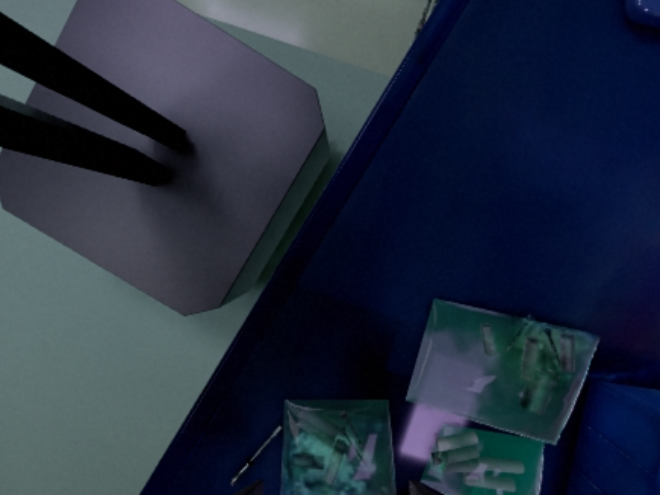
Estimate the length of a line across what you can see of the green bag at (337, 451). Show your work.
Physical span: about 6.2 cm
Opposite edges: (283, 451), (391, 451)
Apparent span = 391 - 283 = 108 px
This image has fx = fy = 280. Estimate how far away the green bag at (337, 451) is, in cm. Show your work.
Distance = focal length * physical span / apparent span = 280 * 6.2 / 108 = 16.1 cm
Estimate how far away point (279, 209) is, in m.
0.659
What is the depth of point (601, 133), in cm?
15.5
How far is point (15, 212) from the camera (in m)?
0.651
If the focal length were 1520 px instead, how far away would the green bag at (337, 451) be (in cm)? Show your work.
Distance = focal length * physical span / apparent span = 1520 * 6.2 / 108 = 87.3 cm
